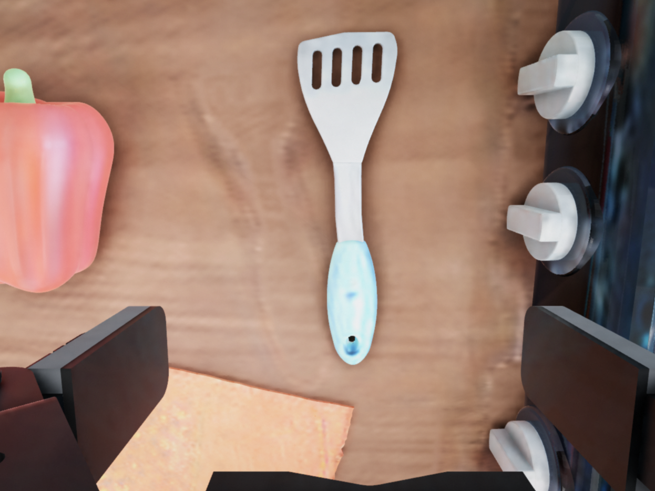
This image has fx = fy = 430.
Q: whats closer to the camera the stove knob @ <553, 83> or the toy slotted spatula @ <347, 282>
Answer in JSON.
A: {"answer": "stove knob"}
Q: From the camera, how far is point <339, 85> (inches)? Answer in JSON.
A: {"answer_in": 6.4}
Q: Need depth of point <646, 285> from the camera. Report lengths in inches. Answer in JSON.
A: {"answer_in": 5.2}
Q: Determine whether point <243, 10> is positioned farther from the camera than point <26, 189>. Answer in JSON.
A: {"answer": true}
